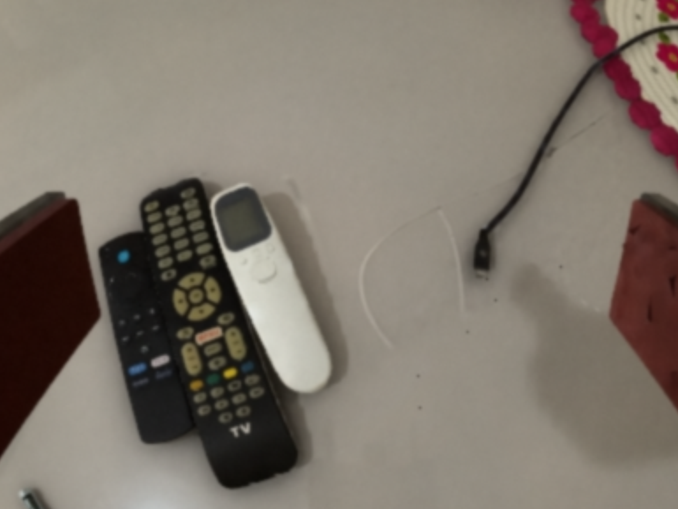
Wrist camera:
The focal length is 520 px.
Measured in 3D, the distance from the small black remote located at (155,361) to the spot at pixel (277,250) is 10 cm.
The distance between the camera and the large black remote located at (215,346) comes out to 31 cm.
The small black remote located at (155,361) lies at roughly 31 cm from the camera.
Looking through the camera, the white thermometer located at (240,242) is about 32 cm away.
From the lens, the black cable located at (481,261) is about 33 cm away.
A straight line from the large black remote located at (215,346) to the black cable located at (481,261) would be 17 cm long.
